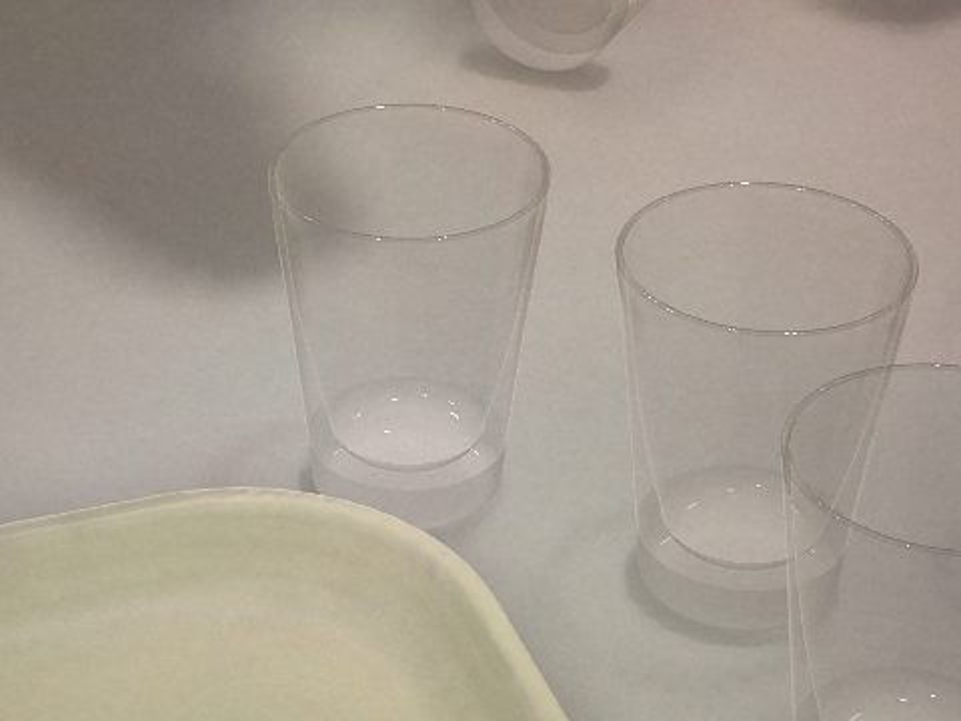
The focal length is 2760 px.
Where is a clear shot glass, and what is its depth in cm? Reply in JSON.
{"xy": [389, 187], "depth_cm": 33.9}
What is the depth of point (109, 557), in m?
0.319
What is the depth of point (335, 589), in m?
0.319
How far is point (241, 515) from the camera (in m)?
0.321
